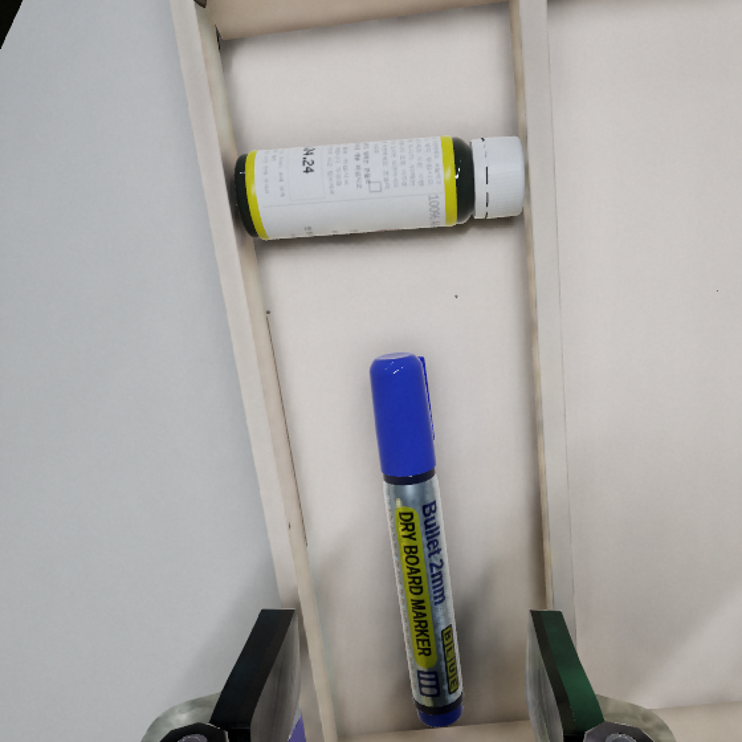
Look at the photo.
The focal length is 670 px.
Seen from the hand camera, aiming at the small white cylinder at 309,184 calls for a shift up.
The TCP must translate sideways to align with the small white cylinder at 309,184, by 2.8 centimeters left.
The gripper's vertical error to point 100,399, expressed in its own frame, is 3.5 centimeters up.
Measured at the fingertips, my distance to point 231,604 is 11.7 centimeters.
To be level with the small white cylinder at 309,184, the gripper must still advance 5.7 centimeters.
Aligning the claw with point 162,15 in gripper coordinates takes 7.3 centimeters left and 14.9 centimeters up.
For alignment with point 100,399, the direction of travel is left.
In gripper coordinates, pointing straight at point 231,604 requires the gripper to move down.
